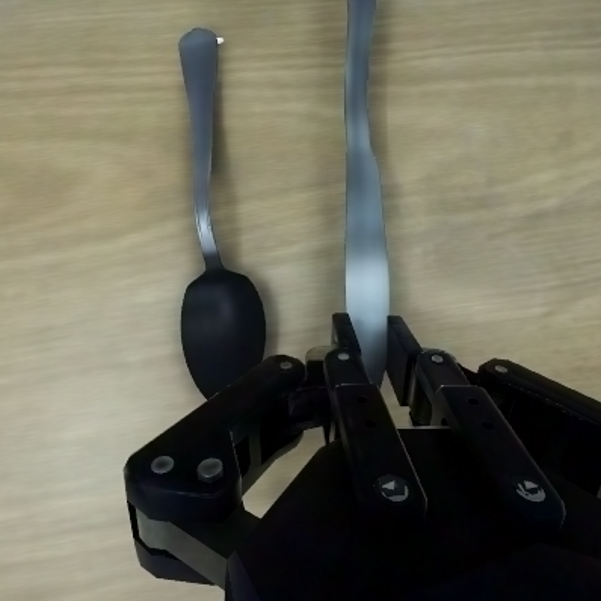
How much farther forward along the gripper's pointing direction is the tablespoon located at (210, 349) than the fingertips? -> 0.016 m
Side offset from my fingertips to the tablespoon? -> left 0.071 m
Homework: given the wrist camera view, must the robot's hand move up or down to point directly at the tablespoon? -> down
